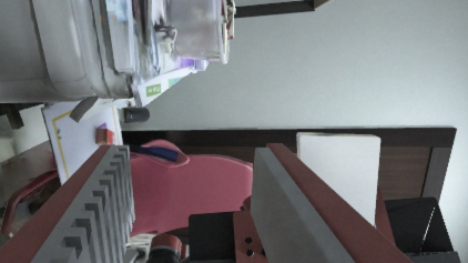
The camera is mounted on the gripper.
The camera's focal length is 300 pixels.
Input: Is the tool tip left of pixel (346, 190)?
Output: Yes
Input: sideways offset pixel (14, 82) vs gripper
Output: 17.7 cm to the left
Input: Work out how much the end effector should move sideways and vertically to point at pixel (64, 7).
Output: 10.7 cm to the left / 5.8 cm up
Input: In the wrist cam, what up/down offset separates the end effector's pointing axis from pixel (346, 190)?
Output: 0.8 cm down
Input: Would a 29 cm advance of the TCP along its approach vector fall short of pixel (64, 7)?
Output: No
